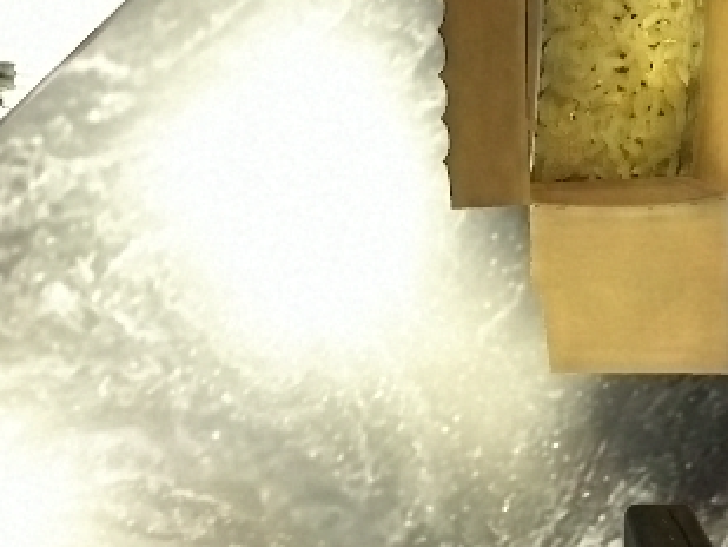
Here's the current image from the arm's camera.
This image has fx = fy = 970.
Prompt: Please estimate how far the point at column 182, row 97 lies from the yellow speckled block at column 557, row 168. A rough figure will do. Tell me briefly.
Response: Close to 0.14 meters.

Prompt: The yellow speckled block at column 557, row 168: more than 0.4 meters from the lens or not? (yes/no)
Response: No.

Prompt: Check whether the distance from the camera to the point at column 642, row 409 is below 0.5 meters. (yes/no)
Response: Yes.

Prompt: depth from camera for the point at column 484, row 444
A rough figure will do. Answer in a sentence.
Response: I'd say 0.34 meters.

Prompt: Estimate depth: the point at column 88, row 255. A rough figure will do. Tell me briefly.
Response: Maybe 0.34 meters.

